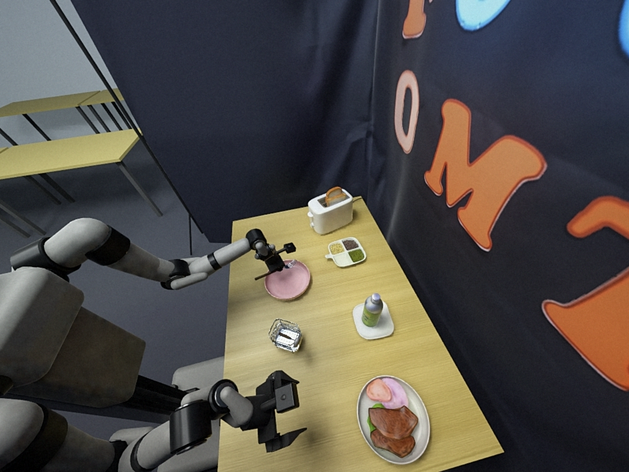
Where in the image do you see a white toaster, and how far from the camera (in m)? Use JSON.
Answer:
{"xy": [317, 212], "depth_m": 1.111}

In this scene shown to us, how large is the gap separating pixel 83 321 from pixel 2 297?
16.9cm

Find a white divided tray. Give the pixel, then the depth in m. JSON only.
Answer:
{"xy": [346, 261], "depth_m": 1.091}

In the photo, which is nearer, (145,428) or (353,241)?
(145,428)

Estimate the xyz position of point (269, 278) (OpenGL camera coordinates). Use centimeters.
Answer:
(-20.4, -20.0, -105.3)

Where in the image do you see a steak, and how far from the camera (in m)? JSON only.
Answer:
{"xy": [402, 416], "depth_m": 0.672}

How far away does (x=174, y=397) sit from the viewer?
3.332 ft

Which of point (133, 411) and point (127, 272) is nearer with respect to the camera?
point (127, 272)

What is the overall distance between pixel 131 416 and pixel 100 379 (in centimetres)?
46.2

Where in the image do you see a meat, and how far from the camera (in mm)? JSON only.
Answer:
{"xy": [409, 443], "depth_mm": 632}

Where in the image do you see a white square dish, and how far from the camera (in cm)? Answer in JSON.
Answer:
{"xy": [382, 331], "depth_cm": 85.3}

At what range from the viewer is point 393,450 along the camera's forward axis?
62.4 cm

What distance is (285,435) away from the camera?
0.464 metres

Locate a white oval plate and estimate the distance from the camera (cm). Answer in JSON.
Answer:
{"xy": [366, 403], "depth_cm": 71.5}

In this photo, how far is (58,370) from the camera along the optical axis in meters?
0.478

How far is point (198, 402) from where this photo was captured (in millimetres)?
409

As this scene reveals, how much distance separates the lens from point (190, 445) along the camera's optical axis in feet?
1.215

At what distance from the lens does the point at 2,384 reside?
0.385m

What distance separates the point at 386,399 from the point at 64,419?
29.31 inches

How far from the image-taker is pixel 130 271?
24.86 inches

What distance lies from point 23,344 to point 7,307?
0.071 meters

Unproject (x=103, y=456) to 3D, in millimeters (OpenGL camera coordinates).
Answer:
(-417, -439, -458)

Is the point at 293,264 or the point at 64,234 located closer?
the point at 64,234
